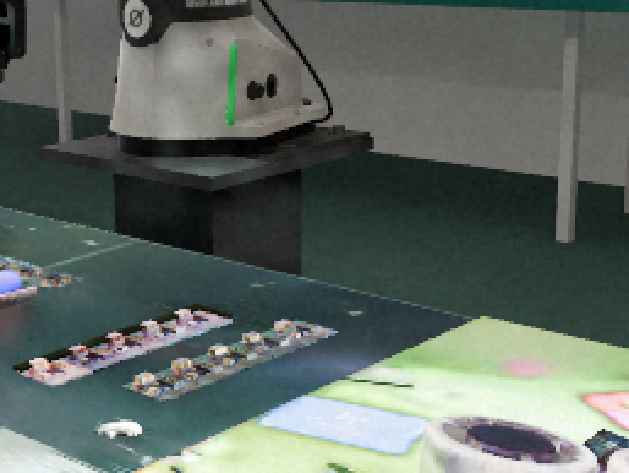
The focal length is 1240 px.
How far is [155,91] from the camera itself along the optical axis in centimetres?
111.3

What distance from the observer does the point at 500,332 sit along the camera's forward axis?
733 millimetres

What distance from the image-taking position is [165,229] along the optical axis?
119.2 centimetres

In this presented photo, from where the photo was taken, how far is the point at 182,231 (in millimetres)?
1178

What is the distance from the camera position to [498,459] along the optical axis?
1.403 feet

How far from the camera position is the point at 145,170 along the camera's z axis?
1.12 m

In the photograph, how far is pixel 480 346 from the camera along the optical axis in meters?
0.71

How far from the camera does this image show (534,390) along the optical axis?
2.121ft

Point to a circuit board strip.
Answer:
(241,359)
